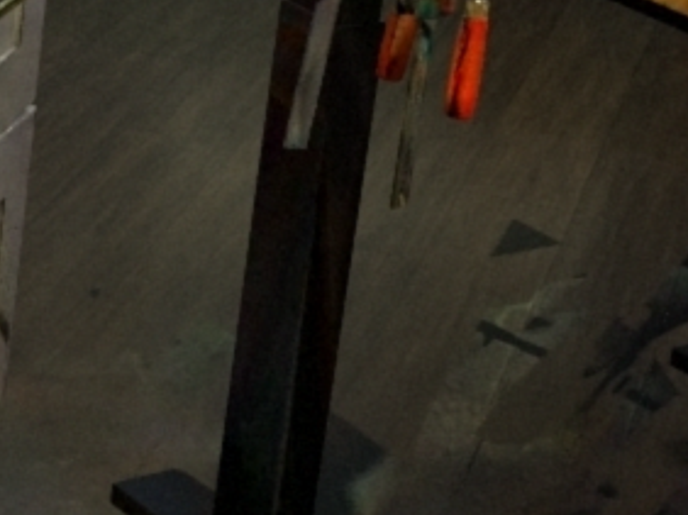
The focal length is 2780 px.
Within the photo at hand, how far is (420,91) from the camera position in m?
1.98

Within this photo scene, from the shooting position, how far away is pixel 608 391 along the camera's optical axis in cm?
313.9

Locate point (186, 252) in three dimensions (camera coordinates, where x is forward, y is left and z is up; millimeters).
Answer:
(3357, 190, 6)

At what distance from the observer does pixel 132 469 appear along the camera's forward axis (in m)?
2.77

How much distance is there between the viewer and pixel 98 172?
3.58 metres

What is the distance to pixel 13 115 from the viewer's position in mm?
2440

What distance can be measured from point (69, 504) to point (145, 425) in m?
0.21

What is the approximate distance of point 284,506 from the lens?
2372 millimetres

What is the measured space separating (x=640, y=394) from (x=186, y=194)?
712mm

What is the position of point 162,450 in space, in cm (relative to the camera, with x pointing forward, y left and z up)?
(281.8, 18.5, -19.6)

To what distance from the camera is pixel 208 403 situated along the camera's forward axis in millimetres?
2944

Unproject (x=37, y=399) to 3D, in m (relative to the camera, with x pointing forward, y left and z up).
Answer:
(2.891, 0.320, -0.148)

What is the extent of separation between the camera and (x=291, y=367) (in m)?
2.31

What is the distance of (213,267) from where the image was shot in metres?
3.32
